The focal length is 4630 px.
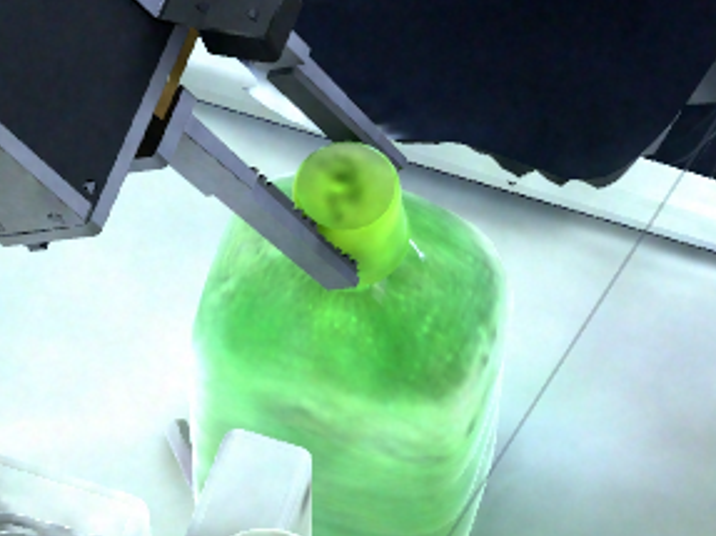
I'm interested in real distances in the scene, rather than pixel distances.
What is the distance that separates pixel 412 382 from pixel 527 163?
0.700 ft

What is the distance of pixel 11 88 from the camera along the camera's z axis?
1.301 meters

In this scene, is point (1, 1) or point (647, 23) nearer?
point (1, 1)

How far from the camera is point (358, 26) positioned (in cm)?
168.4

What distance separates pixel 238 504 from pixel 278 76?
0.446ft

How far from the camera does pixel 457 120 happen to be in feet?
5.461

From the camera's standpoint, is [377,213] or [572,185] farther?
[572,185]

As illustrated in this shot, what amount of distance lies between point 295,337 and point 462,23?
0.258m

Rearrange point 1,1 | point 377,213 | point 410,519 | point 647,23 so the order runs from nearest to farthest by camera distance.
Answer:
point 1,1 < point 377,213 < point 410,519 < point 647,23

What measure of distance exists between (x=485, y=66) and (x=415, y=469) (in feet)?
0.761

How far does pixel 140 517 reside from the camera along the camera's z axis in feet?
4.587

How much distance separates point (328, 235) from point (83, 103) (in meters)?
0.119

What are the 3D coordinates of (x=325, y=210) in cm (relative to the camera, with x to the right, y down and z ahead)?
(-1.0, -1.7, 141.2)

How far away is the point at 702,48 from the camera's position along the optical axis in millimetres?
1660

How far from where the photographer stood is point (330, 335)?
56.96 inches

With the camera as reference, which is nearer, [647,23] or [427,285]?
[427,285]

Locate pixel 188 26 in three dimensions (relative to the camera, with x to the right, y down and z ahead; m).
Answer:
(-0.049, -0.070, 1.340)

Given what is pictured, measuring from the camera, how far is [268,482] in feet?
4.501

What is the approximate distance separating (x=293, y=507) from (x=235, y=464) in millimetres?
22

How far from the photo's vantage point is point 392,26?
1.682 meters

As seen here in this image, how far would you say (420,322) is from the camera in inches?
57.00

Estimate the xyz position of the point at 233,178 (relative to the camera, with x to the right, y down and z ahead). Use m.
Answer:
(-0.037, -0.027, 1.381)

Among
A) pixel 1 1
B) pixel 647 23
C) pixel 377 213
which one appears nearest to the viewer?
pixel 1 1
